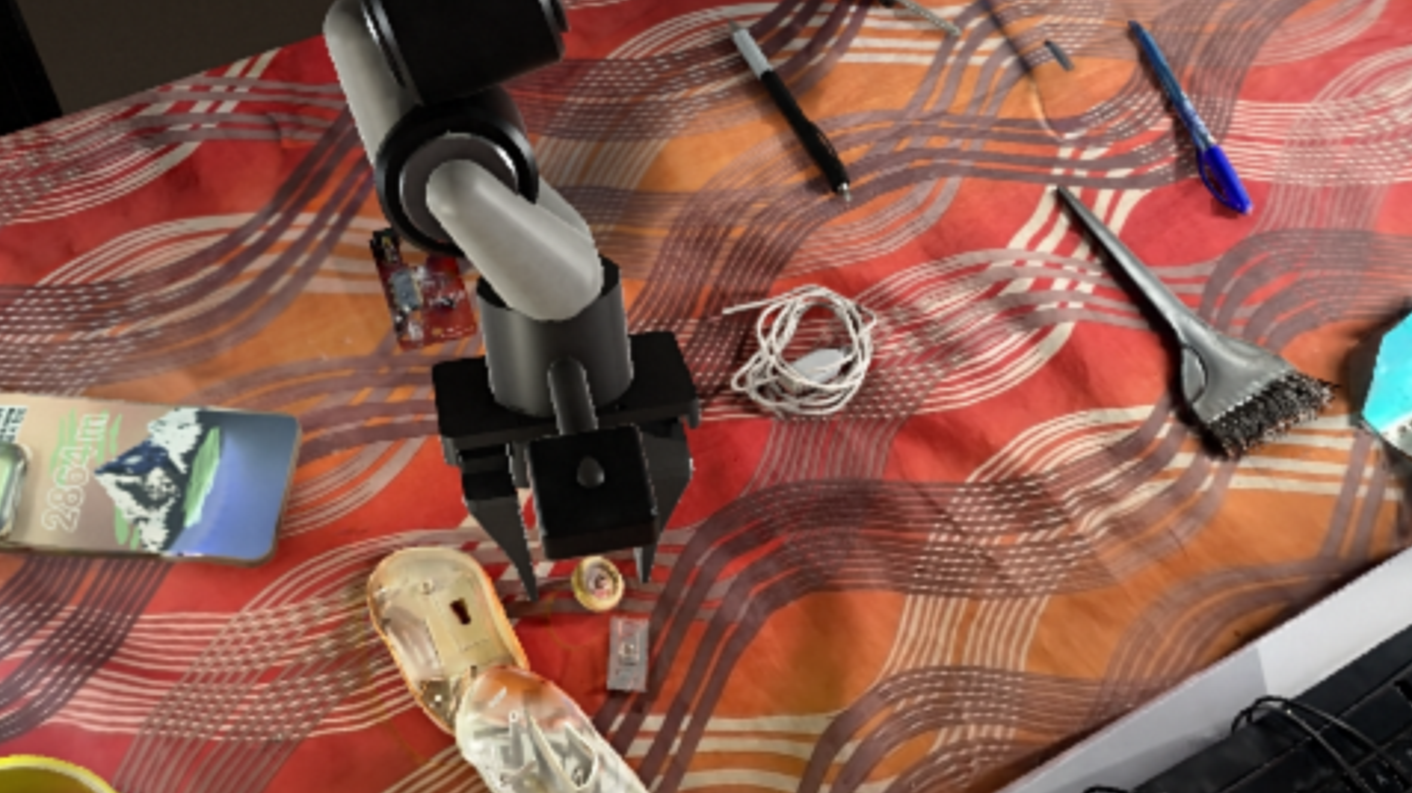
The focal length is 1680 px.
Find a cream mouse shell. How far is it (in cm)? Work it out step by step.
Pixel: (439, 611)
Edges: (396, 659), (500, 602)
Apparent span = √((500 − 396)² + (659 − 602)²) = 119 px
True span ≈ 5.1 cm
Distance from the camera = focal length × true span / apparent span = 1680 × 5.1 / 119 = 72.0 cm
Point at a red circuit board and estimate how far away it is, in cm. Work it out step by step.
Pixel: (407, 282)
Edges: (385, 294), (461, 272)
Apparent span = √((461 − 385)² + (294 − 272)²) = 79 px
True span ≈ 3.9 cm
Distance from the camera = focal length × true span / apparent span = 1680 × 3.9 / 79 = 82.9 cm
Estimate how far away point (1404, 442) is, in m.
0.824
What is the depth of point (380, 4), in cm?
55.9
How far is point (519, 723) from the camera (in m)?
0.704
